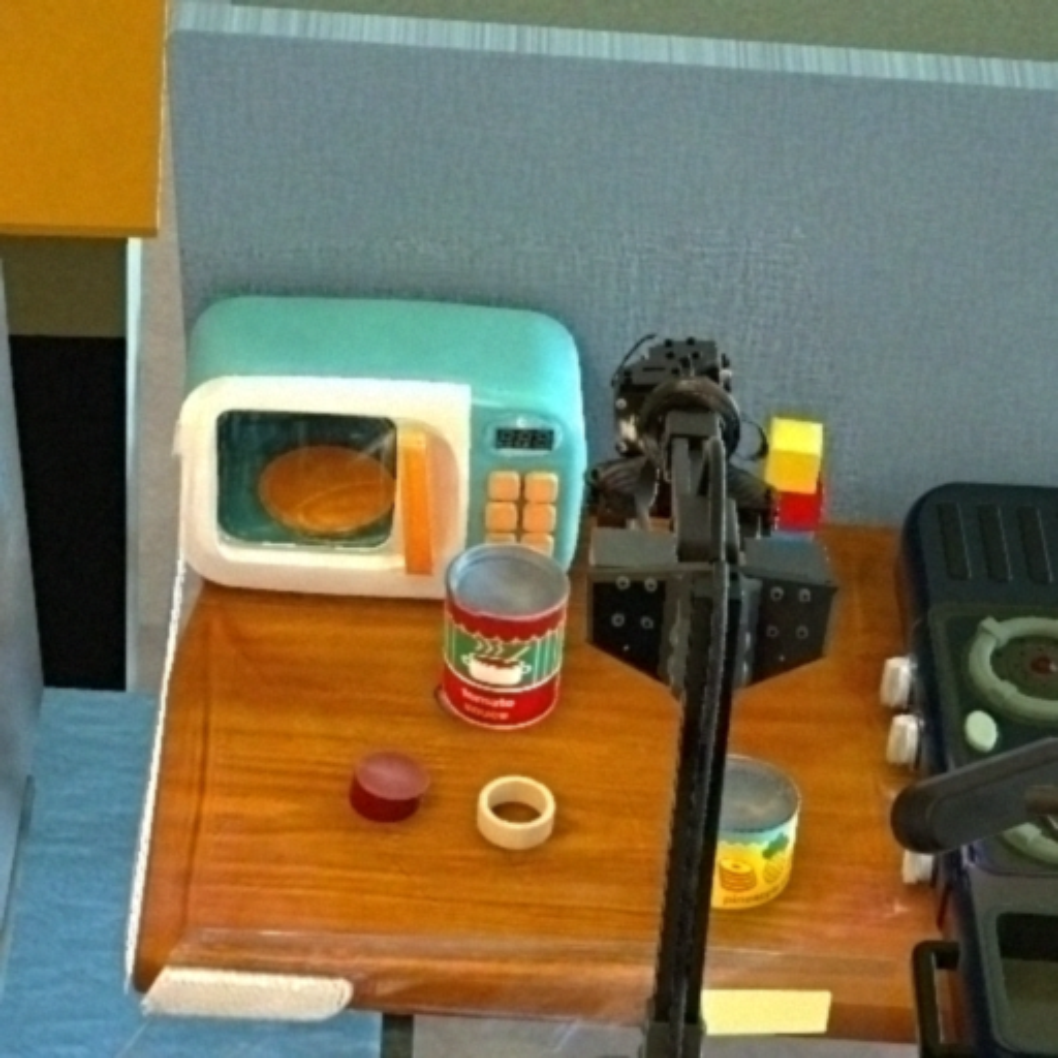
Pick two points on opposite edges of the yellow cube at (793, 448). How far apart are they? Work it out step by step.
True size ≈ 4.0 cm
Opposite edges: (789, 491), (797, 421)
Size in pixels = √((797 - 789)² + (491 - 421)²) = 70 px
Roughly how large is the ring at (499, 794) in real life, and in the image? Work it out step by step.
True size ≈ 4.1 cm
Opposite edges: (477, 813), (553, 813)
Size in pixels = 553 - 477 = 76 px
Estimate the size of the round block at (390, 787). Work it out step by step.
True size ≈ 4.0 cm
Opposite edges: (353, 775), (423, 799)
Size in pixels = √((423 - 353)² + (799 - 775)²) = 74 px
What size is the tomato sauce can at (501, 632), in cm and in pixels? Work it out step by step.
True size ≈ 10.4 cm
Opposite edges: (490, 727), (512, 541)
Size in pixels = √((512 - 490)² + (727 - 541)²) = 187 px
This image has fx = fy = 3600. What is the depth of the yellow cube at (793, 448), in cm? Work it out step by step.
Distance = focal length · true size / size in pixels = 3600 · 4.0 / 70 = 205.7 cm
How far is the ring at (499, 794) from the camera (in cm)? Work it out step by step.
Distance = focal length · true size / size in pixels = 3600 · 4.1 / 76 = 194.2 cm
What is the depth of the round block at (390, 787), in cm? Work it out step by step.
Distance = focal length · true size / size in pixels = 3600 · 4.0 / 74 = 194.6 cm
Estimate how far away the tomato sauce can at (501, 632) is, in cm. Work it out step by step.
Distance = focal length · true size / size in pixels = 3600 · 10.4 / 187 = 200.2 cm
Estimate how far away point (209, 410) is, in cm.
199.0
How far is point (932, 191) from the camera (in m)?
2.022
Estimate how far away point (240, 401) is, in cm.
198.7
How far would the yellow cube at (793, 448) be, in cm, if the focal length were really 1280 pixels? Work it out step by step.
Distance = focal length · true size / size in pixels = 1280 · 4.0 / 70 = 73.1 cm
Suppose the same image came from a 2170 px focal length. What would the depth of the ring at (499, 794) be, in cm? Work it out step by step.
Distance = focal length · true size / size in pixels = 2170 · 4.1 / 76 = 117.1 cm
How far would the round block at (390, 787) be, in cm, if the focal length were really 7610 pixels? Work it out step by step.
Distance = focal length · true size / size in pixels = 7610 · 4.0 / 74 = 411.4 cm
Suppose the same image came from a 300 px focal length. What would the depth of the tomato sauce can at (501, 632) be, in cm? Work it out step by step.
Distance = focal length · true size / size in pixels = 300 · 10.4 / 187 = 16.7 cm
